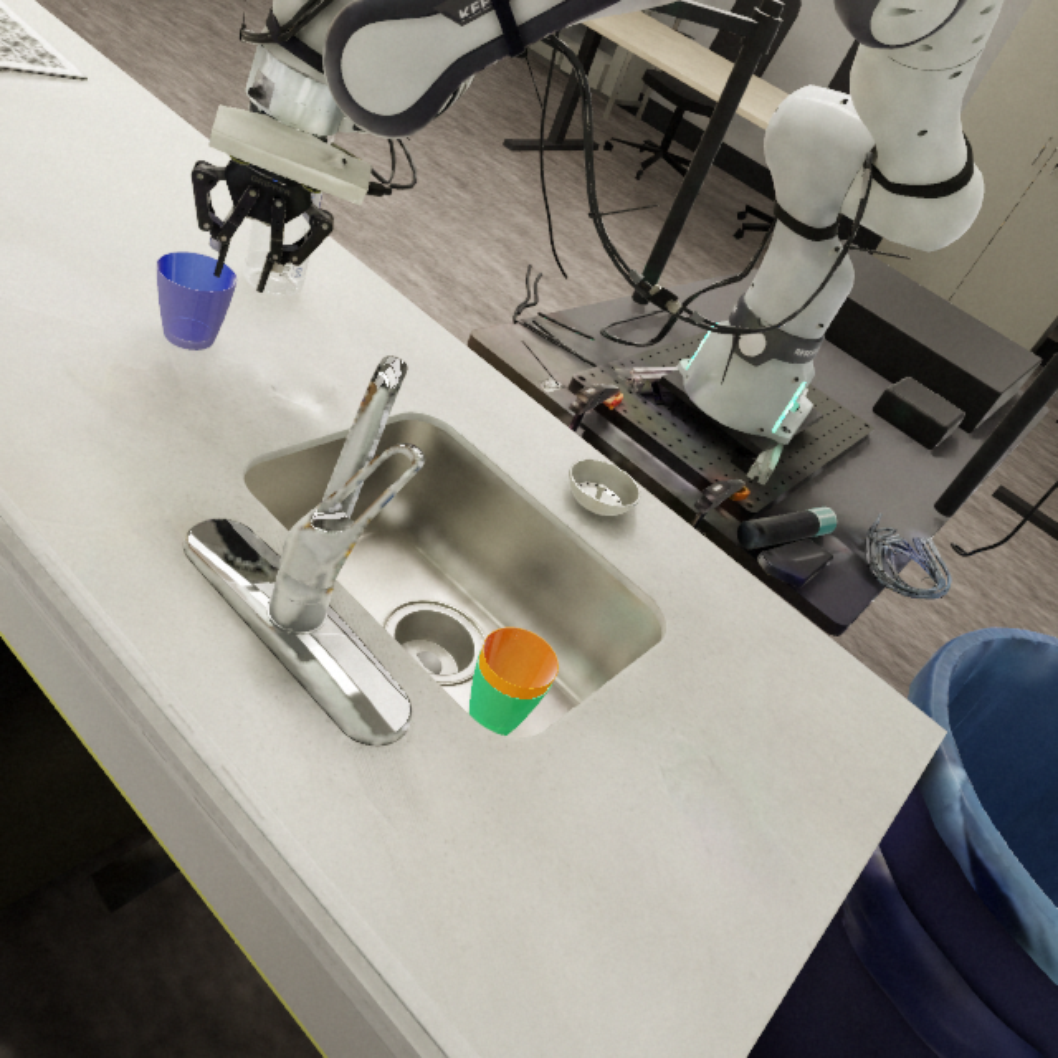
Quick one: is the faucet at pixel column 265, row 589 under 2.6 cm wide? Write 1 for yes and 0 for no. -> 0
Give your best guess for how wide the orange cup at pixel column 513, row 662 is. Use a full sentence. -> Side to side, the width of the orange cup at pixel column 513, row 662 is about 7.8 cm.
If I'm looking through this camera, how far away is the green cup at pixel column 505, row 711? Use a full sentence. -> The depth at the green cup at pixel column 505, row 711 is 85.8 cm.
